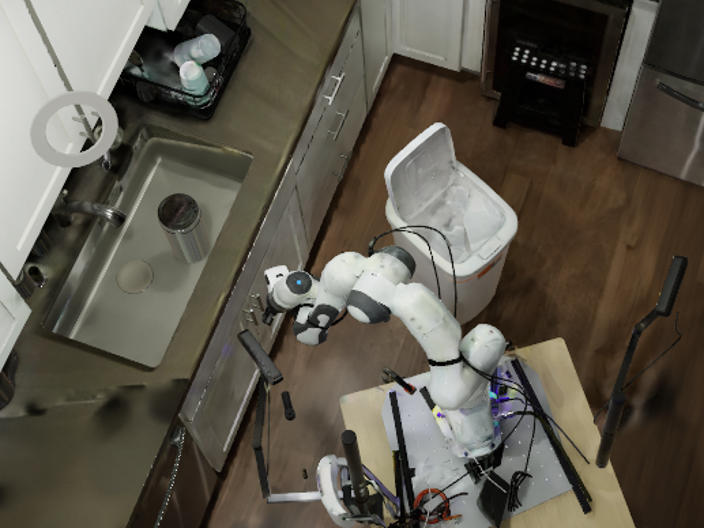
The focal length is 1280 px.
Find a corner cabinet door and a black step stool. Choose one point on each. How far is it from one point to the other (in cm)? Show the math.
Corner cabinet door: at (435, 37), depth ~ 473.9 cm
Black step stool: at (538, 75), depth ~ 459.6 cm
Difference in the image plane ~ 39.8 cm
Depth difference = 473.9 - 459.6 = 14.3 cm
Straight-line distance = sqrt(difference in the image plane**2 + depth difference**2) = sqrt(39.8**2 + 14.3**2) = 42.3 cm
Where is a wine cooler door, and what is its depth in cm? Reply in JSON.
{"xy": [601, 30], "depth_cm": 430.7}
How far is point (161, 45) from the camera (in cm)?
400.0
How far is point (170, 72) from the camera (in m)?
3.956
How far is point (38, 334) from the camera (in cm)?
361.2
